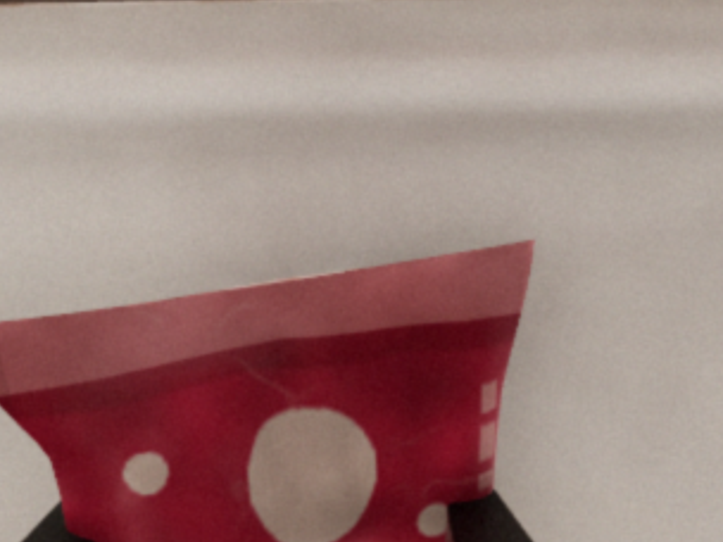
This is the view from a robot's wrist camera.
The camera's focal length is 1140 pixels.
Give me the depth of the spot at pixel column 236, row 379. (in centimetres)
11.3 centimetres
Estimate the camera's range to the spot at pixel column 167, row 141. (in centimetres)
14.6 centimetres
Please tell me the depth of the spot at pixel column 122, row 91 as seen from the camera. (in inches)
5.3 inches
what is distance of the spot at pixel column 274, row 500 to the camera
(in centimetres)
11.7 centimetres
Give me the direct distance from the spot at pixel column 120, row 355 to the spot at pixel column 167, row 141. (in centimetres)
4.7 centimetres
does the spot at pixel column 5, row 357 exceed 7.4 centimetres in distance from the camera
yep
